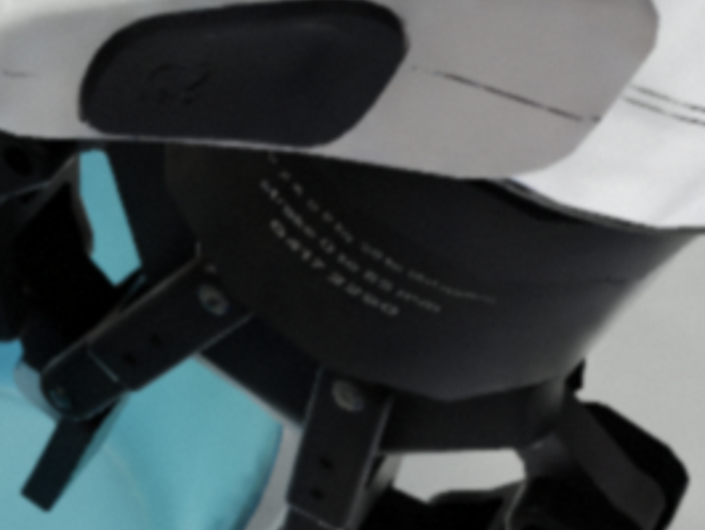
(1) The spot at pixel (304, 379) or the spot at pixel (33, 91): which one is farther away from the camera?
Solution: The spot at pixel (304, 379).
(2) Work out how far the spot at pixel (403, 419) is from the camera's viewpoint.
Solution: 30.8 centimetres.
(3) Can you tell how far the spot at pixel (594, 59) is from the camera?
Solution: 19.9 centimetres.
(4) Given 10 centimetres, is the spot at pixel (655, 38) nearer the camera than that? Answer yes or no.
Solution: No.
